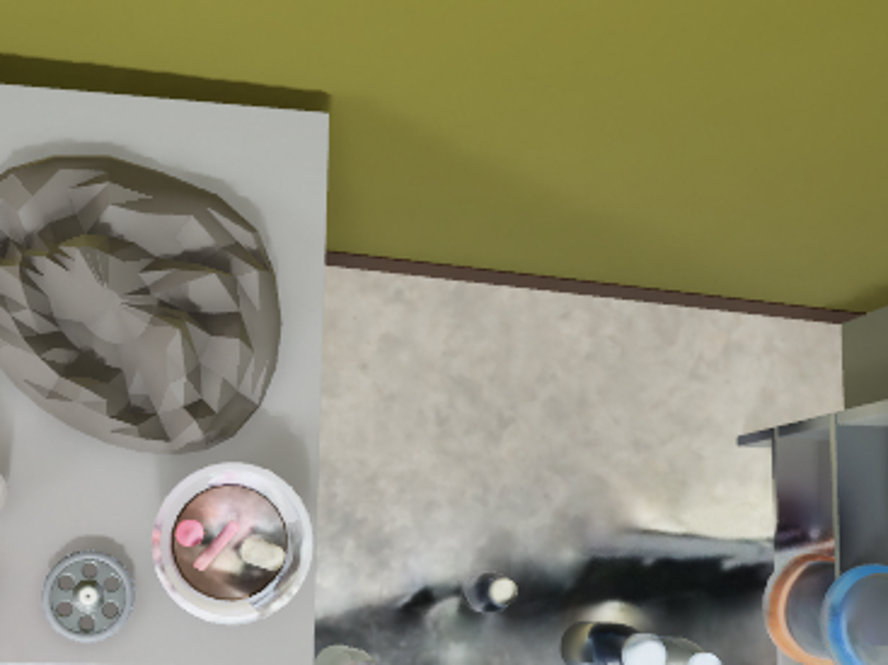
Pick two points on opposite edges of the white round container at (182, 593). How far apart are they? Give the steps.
Physical span ≈ 9.4 cm
Edges: (232, 462), (232, 623)
Span in the image = 623 − 462 = 161 px
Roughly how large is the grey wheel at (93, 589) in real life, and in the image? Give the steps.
Physical span ≈ 5.4 cm
Edges: (55, 628), (120, 563)
Span in the image = √((120 − 55)² + (628 − 563)²) = 92 px
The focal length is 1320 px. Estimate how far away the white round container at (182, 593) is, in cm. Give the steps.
Distance = focal length × physical span ÷ span in the image = 1320 × 9.4 ÷ 161 = 77.1 cm
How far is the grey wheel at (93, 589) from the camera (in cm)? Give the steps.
Distance = focal length × physical span ÷ span in the image = 1320 × 5.4 ÷ 92 = 77.5 cm
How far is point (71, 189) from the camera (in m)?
0.812
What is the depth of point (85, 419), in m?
0.794
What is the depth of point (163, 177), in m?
0.843
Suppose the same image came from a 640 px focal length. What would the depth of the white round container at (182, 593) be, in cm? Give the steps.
Distance = focal length × physical span ÷ span in the image = 640 × 9.4 ÷ 161 = 37.4 cm
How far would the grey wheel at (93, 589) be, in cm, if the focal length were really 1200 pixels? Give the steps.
Distance = focal length × physical span ÷ span in the image = 1200 × 5.4 ÷ 92 = 70.4 cm
